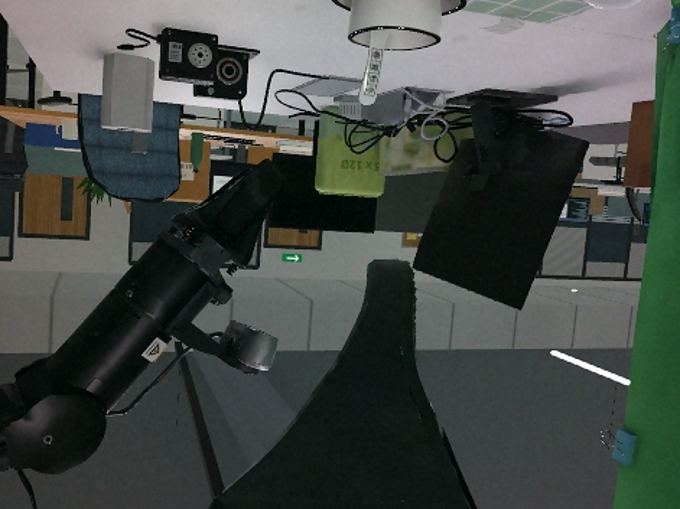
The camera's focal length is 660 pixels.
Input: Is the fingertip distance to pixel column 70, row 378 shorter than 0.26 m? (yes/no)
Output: no
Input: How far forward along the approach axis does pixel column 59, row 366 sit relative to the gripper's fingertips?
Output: about 0.243 m
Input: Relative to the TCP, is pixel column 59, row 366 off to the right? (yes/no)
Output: no
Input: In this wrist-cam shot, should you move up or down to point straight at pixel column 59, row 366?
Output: down
